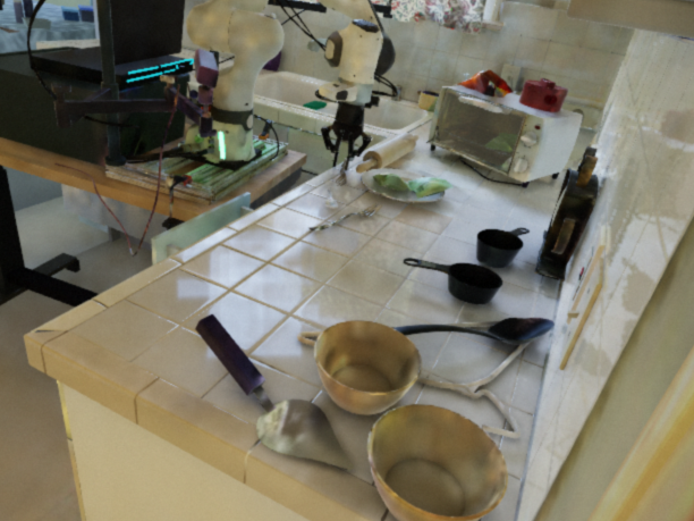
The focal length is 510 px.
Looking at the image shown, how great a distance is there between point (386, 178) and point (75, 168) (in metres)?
0.840

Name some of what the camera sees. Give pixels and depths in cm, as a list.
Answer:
- copper-gold bowl (462,481): 54.7 cm
- red container (547,97): 142.8 cm
- pie server (302,420): 59.2 cm
- white toaster oven (477,116): 149.5 cm
- rolling pin (392,150): 143.4 cm

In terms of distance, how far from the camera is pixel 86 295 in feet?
6.442

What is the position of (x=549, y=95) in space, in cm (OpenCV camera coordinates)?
(56.2, -45.6, 142.5)

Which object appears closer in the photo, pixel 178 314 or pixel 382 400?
pixel 382 400

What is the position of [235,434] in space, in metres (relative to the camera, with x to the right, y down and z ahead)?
(-0.124, 0.193, 0.564)

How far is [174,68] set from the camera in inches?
61.36

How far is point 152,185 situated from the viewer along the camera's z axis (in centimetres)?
132.0

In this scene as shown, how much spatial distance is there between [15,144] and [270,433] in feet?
4.384

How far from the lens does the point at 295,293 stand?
32.54 inches

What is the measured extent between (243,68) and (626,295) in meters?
1.180

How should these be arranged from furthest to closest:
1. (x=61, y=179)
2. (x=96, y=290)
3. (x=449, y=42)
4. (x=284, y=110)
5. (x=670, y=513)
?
(x=96, y=290), (x=449, y=42), (x=284, y=110), (x=61, y=179), (x=670, y=513)

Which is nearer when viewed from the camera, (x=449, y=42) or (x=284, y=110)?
(x=284, y=110)

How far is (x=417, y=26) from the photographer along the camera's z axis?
2.147 metres

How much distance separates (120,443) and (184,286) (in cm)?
24.0

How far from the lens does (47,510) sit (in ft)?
4.525

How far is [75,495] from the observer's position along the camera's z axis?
142.7 centimetres

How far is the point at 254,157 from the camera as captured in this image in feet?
5.003
